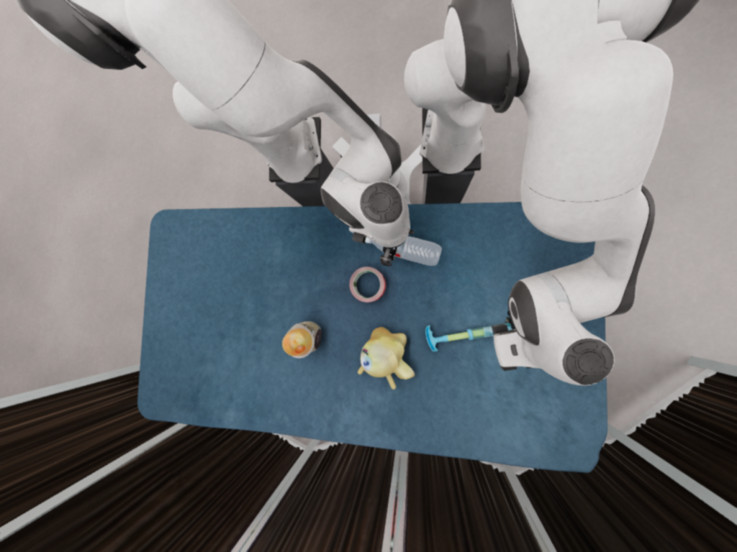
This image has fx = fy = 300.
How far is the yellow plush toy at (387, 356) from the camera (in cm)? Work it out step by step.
True size ≈ 14.4 cm
Edge pixels: (363, 346), (410, 366)
Size in the image = √((410 − 363)² + (366 − 346)²) = 51 px
Depth = focal length × true size / size in the image = 300 × 14.4 / 51 = 84.7 cm
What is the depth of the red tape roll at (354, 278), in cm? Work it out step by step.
True size ≈ 10.6 cm
Edge pixels: (367, 266), (367, 302)
Size in the image = 302 − 266 = 36 px
Depth = focal length × true size / size in the image = 300 × 10.6 / 36 = 88.3 cm
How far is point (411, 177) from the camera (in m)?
1.657
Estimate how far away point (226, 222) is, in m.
1.017
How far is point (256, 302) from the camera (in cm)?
98.0
